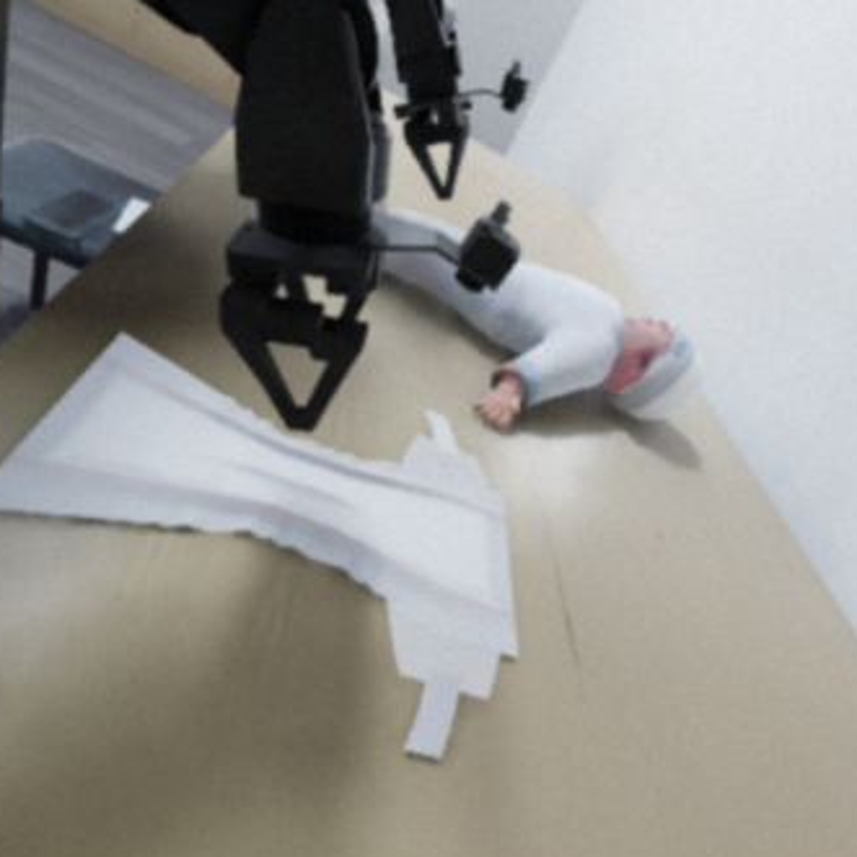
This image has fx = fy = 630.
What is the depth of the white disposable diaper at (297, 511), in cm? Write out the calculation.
Physical size ≈ 32.9 cm
Endpoints: (73, 386), (515, 634)
Size in the image = √((515 − 73)² + (634 − 386)²) = 507 px
Depth = focal length × physical size / size in the image = 630 × 32.9 / 507 = 40.9 cm
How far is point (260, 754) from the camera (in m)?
0.296
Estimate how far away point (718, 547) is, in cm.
67.2
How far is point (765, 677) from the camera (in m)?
0.541
